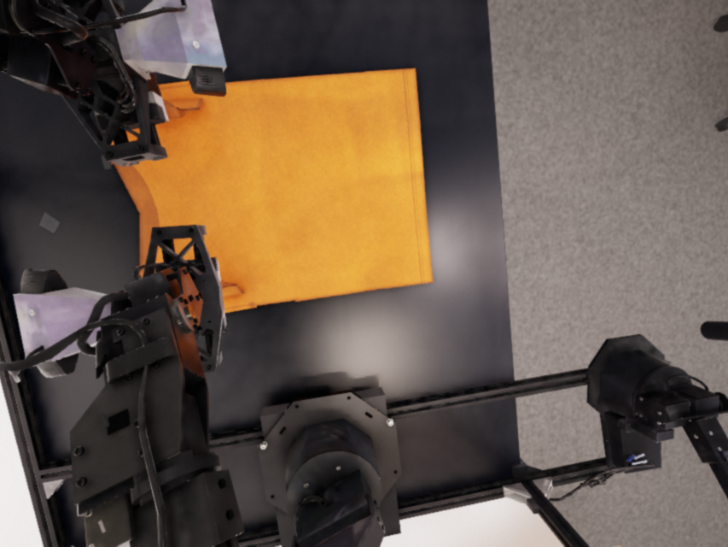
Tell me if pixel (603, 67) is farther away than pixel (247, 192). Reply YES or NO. YES
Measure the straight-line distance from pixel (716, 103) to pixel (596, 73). 0.53 m
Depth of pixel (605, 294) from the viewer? 1.46 m
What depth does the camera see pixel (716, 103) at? 1.44 m
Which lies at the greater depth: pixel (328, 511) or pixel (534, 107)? Pixel (534, 107)
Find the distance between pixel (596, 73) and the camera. 1.35 m
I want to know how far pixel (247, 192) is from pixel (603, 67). 1.50 m
